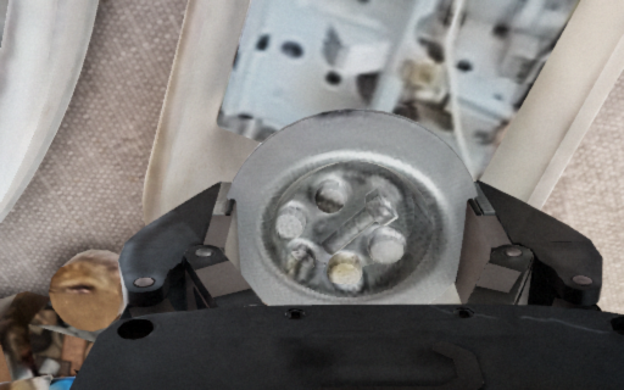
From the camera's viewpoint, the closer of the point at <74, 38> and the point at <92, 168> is the point at <74, 38>.
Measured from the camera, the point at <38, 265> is 0.270 m away.
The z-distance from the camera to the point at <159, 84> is 0.230 m.
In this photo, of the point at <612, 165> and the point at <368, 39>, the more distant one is the point at <612, 165>.
